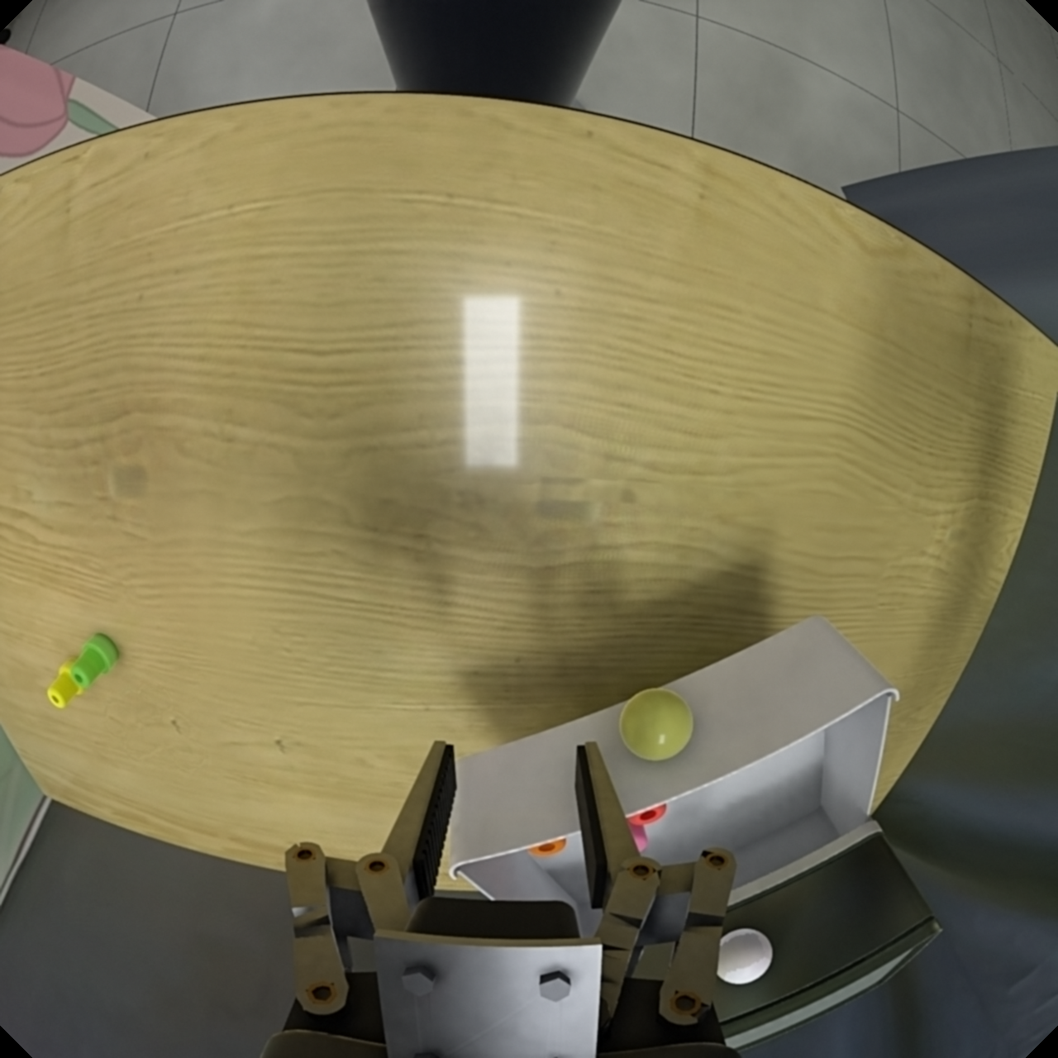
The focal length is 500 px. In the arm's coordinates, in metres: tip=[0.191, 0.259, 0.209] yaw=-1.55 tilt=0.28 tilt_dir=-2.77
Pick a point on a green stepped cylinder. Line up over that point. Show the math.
Green stepped cylinder: at (96, 653)
Spot straight below the gripper: (500, 610)
Gap right in the picture ~ -0.281 m
Gap up in the picture ~ -0.025 m
Picture right, in the arm's axes = (cos(yaw), sin(yaw)) = (cos(-1.55), sin(-1.55)) = (0.021, -1.000)
Picture up, in the arm's axes = (-sin(yaw), cos(yaw)) = (1.000, 0.021)
Move = gap right * picture right + gap up * picture up = -0.281 * (0.021, -1.000) + (-0.025) * (1.000, 0.021) = (-0.031, 0.280) m
Target = tip + move = (0.191, 0.259) + (-0.031, 0.280) = (0.160, 0.539) m
Length of the move = sqrt((-0.031)**2 + 0.280**2) = 0.282 m
Lined up already (within 0.02 m)? 0.282 >= 0.02, so no
